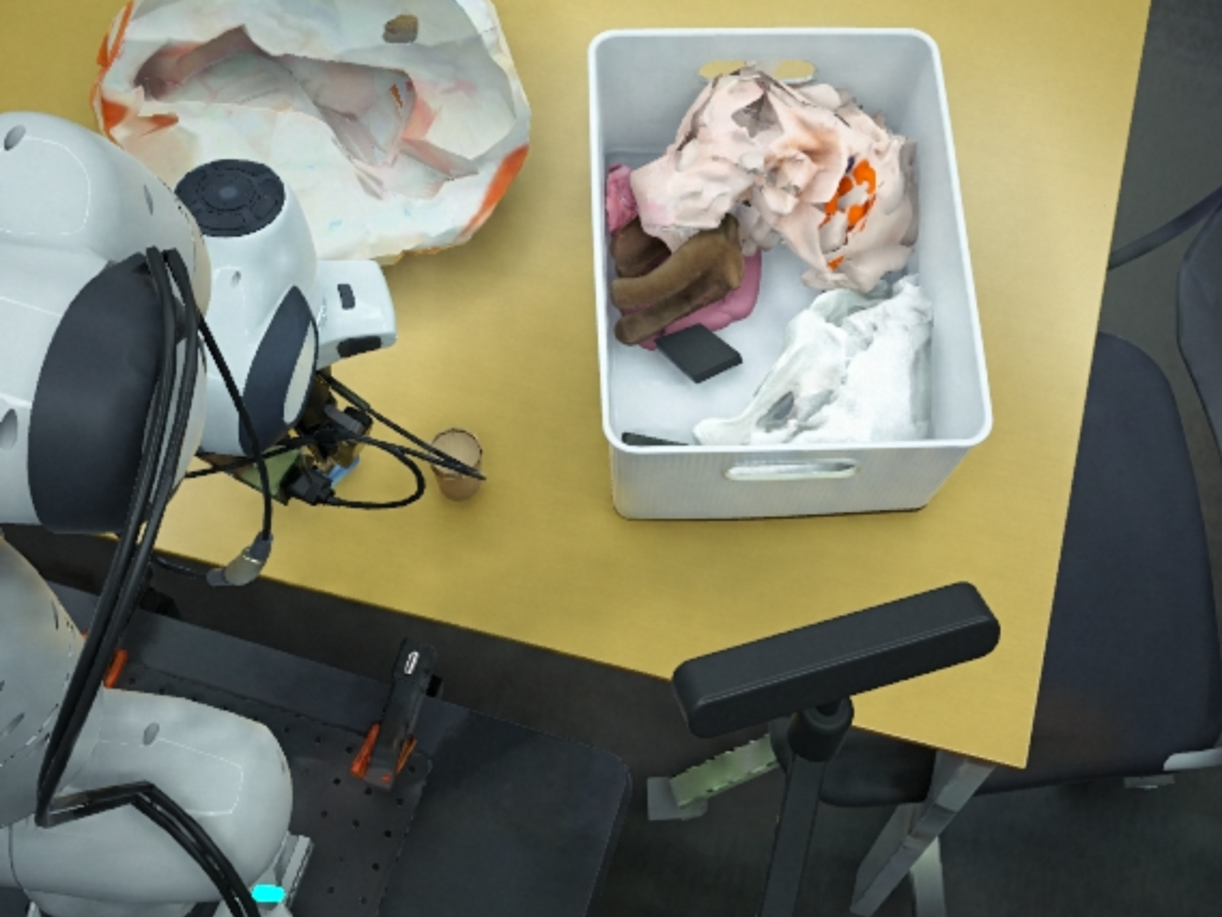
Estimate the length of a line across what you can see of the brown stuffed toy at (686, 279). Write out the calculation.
Physical size: about 10.5 cm
Edges: (613, 281), (741, 278)
Size in pixels = sqrt((741 - 613)^2 + (281 - 278)^2) = 128 px
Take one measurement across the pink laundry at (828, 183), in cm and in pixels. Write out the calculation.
Physical size: about 21.2 cm
Edges: (675, 142), (918, 207)
Size in pixels = sqrt((918 - 675)^2 + (207 - 142)^2) = 252 px
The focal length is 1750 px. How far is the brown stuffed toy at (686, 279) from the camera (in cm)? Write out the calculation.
Depth = focal length * physical size / size in pixels = 1750 * 10.5 / 128 = 143.6 cm
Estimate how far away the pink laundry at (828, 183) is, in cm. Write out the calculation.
Depth = focal length * physical size / size in pixels = 1750 * 21.2 / 252 = 147.2 cm
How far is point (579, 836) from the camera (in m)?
1.32
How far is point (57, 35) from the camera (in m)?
1.58
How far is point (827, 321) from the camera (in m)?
1.44
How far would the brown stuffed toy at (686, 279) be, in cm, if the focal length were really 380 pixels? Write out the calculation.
Depth = focal length * physical size / size in pixels = 380 * 10.5 / 128 = 31.2 cm
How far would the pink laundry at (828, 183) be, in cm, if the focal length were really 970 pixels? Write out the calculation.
Depth = focal length * physical size / size in pixels = 970 * 21.2 / 252 = 81.6 cm
